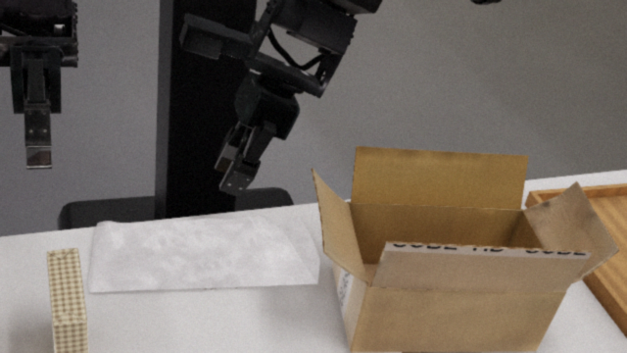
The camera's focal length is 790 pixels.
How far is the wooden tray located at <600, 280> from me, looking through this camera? The distance between the lens and the wooden tray located at <600, 280> is 986 mm.
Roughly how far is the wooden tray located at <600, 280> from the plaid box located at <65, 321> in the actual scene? The vector from the wooden tray located at <600, 280> to the plaid box located at <65, 321> has a length of 641 mm.
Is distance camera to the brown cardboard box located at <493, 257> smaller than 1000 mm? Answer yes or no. yes
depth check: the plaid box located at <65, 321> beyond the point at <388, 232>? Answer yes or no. no
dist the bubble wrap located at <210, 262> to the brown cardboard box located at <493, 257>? A straight line from the bubble wrap located at <210, 262> to the brown cardboard box located at <493, 257> would be 338 mm long.
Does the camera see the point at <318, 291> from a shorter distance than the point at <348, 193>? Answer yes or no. yes
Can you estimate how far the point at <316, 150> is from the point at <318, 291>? A straight line from the point at <318, 291> to the point at <316, 150> would be 1673 mm long.
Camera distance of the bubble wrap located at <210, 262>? From the lens, the bubble wrap located at <210, 262> is about 940 mm away.
